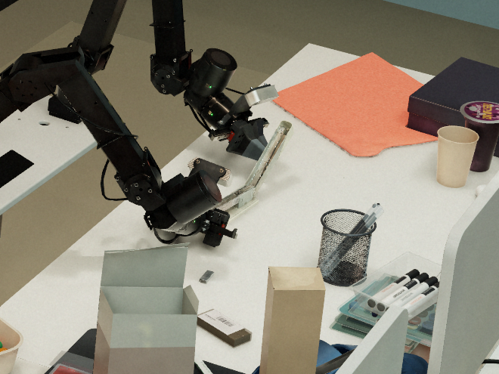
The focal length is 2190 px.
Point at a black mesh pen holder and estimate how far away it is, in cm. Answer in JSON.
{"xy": [338, 278], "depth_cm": 356.7}
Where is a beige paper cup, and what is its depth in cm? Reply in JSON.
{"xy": [460, 146], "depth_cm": 390.8}
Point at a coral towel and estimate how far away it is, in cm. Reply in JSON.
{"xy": [332, 102], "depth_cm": 422.5}
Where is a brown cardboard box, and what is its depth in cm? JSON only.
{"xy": [298, 301], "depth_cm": 295.4}
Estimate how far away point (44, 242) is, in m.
5.161
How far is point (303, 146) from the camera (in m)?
4.044
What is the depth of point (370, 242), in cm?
357.1
